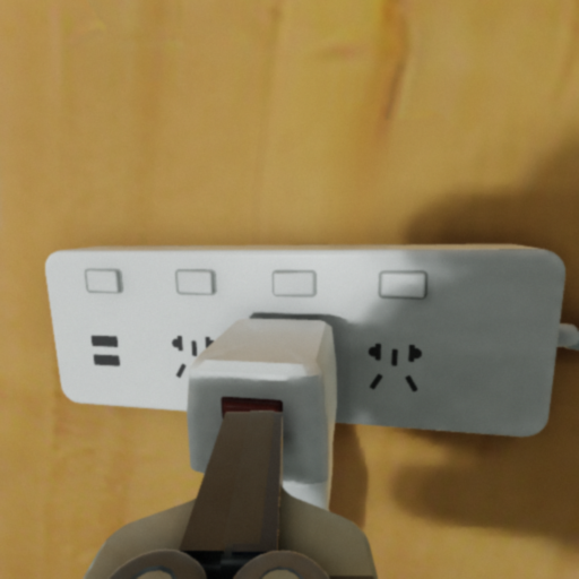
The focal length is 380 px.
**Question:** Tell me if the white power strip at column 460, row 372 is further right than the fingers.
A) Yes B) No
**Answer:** A

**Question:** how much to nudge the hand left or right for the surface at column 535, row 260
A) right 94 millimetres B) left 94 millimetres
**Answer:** A

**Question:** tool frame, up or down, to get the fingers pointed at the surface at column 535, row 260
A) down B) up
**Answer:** B

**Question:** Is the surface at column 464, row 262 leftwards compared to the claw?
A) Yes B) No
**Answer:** B

